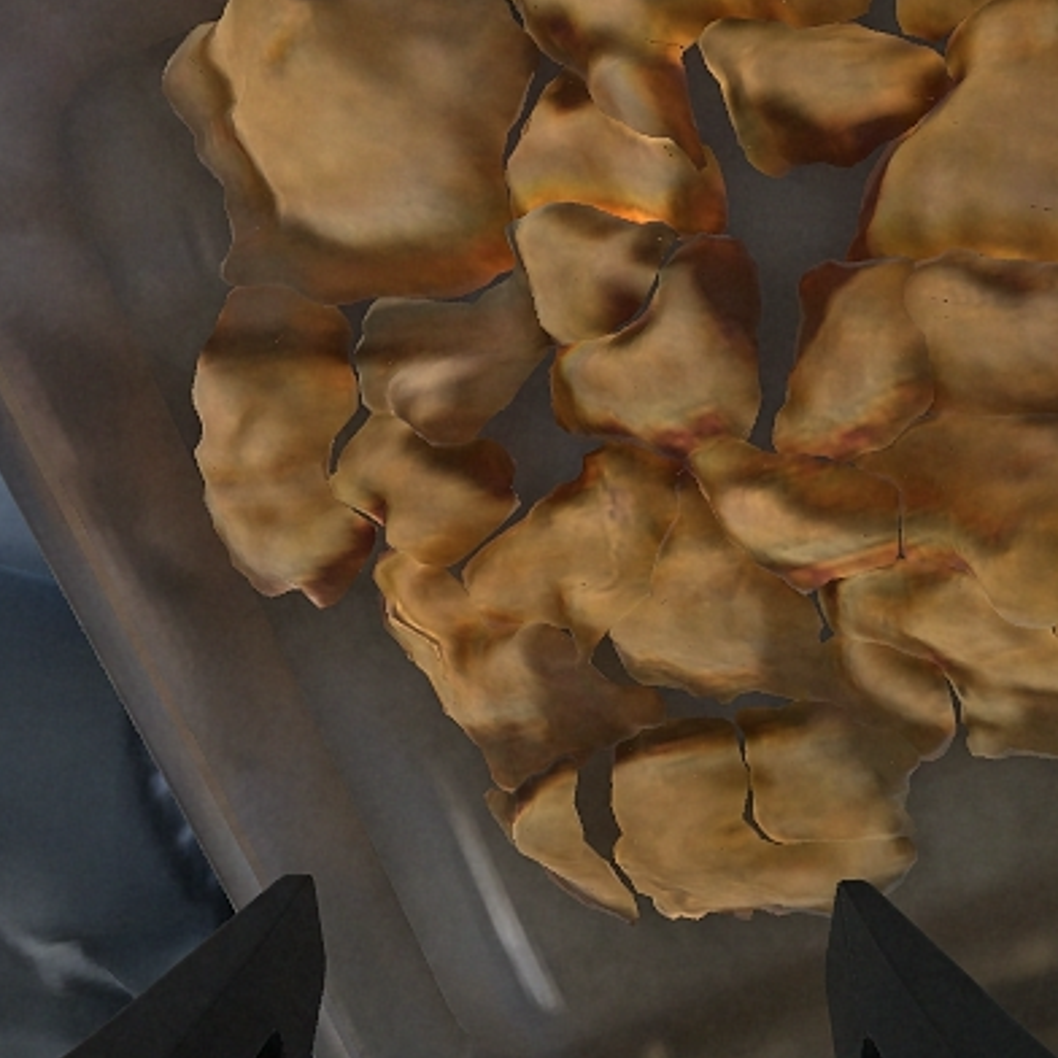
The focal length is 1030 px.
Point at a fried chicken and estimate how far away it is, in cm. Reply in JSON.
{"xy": [344, 90], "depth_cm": 15.1}
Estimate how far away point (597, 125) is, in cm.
16.3
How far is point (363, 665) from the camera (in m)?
0.194
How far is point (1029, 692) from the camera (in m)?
0.188
